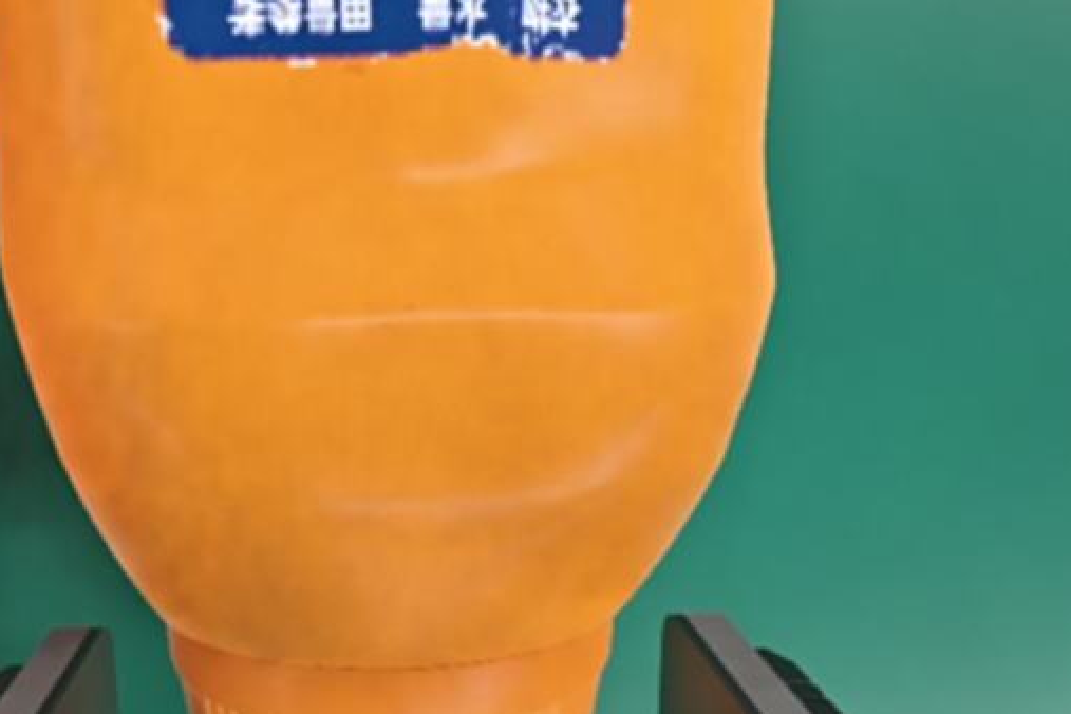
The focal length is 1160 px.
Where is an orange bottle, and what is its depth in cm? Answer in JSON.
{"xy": [296, 256], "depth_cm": 10.3}
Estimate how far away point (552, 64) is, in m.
0.107
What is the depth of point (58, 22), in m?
0.106
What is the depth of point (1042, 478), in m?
0.183
